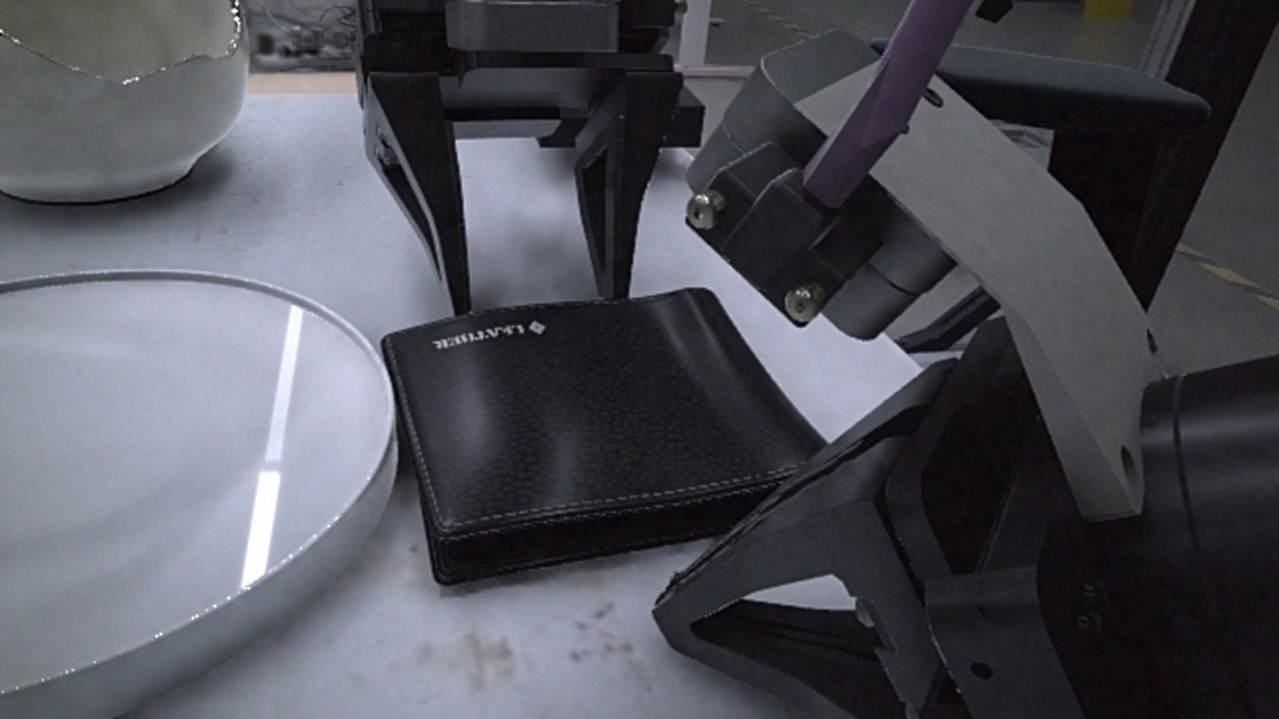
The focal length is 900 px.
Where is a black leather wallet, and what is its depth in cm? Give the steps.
Location: (676, 388)
Opposite edges: (410, 459), (781, 390)
Span in the image = √((781 - 410)² + (459 - 390)²) = 377 px
Actual span ≈ 10.7 cm
Depth = focal length · actual span / span in the image = 900 · 10.7 / 377 = 25.5 cm
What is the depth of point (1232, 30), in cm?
128.4
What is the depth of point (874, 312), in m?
0.136
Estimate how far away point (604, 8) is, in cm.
23.3
